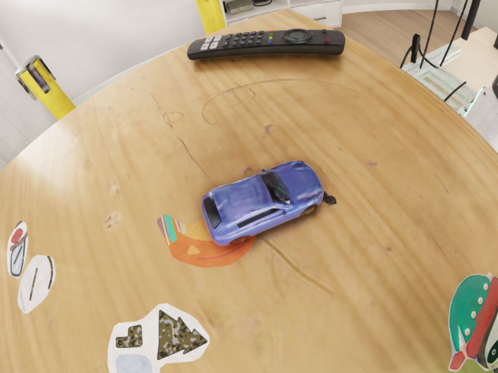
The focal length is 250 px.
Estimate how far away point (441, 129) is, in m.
0.15
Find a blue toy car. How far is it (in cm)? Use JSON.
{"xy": [241, 215], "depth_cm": 12.1}
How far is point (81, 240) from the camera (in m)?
0.15
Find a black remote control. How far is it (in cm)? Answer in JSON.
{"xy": [329, 39], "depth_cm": 20.0}
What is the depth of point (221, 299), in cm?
12.3
